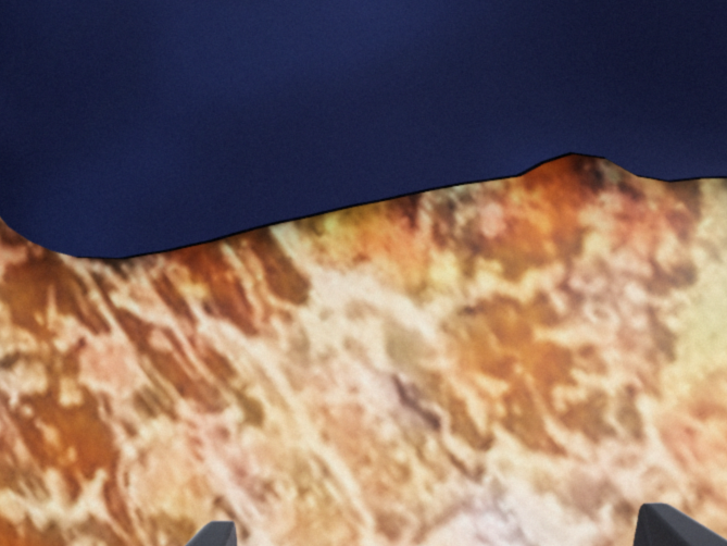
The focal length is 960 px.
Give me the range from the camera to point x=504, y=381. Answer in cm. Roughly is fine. 25
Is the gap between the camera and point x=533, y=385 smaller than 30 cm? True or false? True.
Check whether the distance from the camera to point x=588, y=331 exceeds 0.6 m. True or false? False.
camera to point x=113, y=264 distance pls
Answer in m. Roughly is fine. 0.26
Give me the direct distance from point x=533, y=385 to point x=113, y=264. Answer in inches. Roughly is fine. 5
